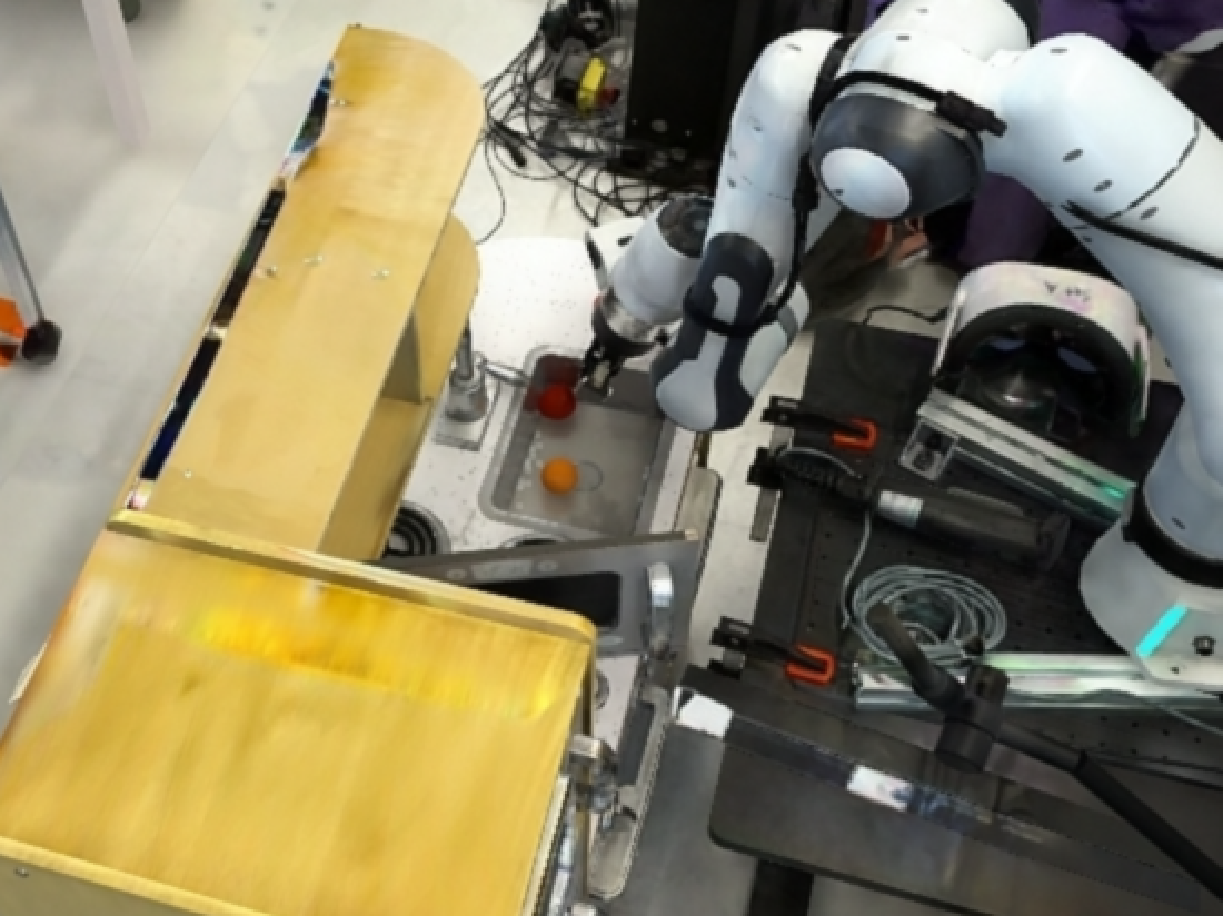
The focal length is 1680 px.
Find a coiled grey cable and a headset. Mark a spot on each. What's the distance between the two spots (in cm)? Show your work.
Coiled grey cable: at (906, 579), depth: about 150.9 cm
Headset: at (1068, 334), depth: about 153.0 cm
Gap across the image: about 26.9 cm
Depth gap = 153.0 - 150.9 = 2.1 cm
Total distance = sqrt(gap across the image^2 + depth gap^2) = sqrt(26.9^2 + 2.1^2) = 27.0 cm
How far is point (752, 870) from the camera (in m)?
2.109
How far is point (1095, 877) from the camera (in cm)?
137.2
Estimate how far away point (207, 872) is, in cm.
112.2
